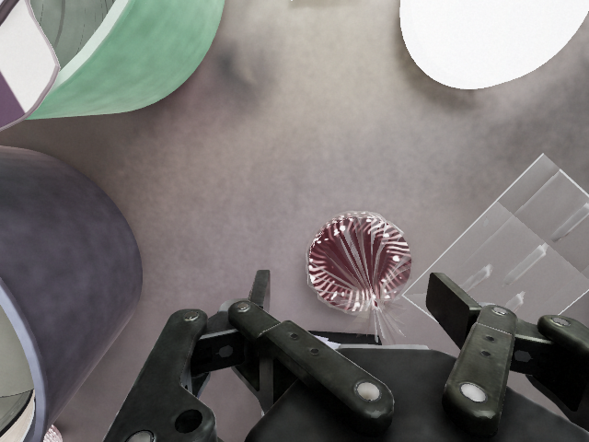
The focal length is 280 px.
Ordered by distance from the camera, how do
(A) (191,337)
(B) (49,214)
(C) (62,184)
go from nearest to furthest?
(A) (191,337)
(B) (49,214)
(C) (62,184)

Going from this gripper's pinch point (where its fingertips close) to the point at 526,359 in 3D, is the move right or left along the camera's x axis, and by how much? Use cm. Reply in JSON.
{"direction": "right", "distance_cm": 5.7}

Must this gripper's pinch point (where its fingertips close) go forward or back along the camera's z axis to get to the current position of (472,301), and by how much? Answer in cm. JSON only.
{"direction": "back", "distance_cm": 4.6}

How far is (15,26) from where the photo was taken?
0.194 meters

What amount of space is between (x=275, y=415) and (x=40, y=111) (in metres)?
0.329

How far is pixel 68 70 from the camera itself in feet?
0.672

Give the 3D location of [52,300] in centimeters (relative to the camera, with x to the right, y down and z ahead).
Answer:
(-25.8, 8.5, 30.3)

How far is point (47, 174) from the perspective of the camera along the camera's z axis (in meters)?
0.391

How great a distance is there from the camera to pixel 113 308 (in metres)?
0.415

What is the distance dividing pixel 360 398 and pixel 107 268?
43.8 centimetres

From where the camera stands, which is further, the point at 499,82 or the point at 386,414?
the point at 499,82

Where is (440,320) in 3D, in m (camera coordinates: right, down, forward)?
(0.073, 0.050, 0.142)

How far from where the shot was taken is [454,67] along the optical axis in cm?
36.3

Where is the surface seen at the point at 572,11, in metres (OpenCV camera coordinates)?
(0.336, -0.253, 0.342)

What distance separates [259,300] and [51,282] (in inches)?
12.26

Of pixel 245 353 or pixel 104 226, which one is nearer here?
pixel 245 353

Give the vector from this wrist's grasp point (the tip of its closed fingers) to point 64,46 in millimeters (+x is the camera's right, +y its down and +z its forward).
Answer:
(-224, -180, 70)

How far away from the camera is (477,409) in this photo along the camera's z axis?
0.063 meters

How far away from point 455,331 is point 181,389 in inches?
4.61

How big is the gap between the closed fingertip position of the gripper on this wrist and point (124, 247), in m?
0.413

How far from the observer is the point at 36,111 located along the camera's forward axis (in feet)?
0.829

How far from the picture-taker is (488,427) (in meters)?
0.062

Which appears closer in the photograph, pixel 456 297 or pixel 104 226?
pixel 456 297

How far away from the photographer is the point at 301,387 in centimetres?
7.6

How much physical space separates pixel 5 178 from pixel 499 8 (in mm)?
621

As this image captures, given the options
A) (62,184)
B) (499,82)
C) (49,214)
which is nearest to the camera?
(49,214)

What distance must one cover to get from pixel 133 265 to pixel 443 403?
1.659 ft
